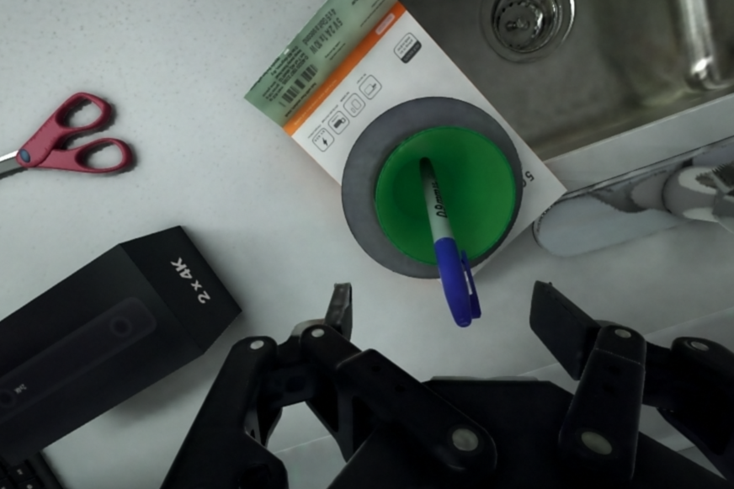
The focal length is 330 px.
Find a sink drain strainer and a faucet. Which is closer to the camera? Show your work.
Sink drain strainer: at (518, 23), depth ~ 42.5 cm
Faucet: at (691, 191), depth ~ 25.6 cm
Comparison: 25.6 < 42.5
Closer to the camera: faucet
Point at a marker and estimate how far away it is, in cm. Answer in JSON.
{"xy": [437, 227], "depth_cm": 19.1}
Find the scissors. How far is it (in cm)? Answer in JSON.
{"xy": [44, 149], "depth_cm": 28.7}
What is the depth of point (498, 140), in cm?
20.3
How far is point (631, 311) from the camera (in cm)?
32.3
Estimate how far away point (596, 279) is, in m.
0.317
